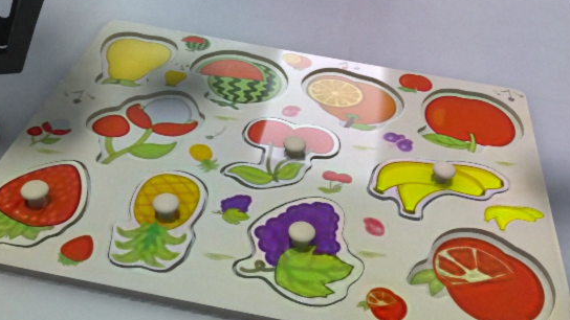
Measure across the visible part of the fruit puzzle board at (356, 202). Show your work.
Actual span ≈ 29.5 cm
Edge pixels: (13, 142), (557, 237)
Span in pixels = √((557 - 13)² + (237 - 142)²) = 552 px
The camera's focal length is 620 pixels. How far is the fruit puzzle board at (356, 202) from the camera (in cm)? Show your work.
Distance = focal length · actual span / span in pixels = 620 · 29.5 / 552 = 33.1 cm
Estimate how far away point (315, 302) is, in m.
0.280
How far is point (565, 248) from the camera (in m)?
0.331
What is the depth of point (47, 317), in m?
0.271
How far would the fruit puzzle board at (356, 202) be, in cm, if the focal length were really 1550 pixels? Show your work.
Distance = focal length · actual span / span in pixels = 1550 · 29.5 / 552 = 82.8 cm
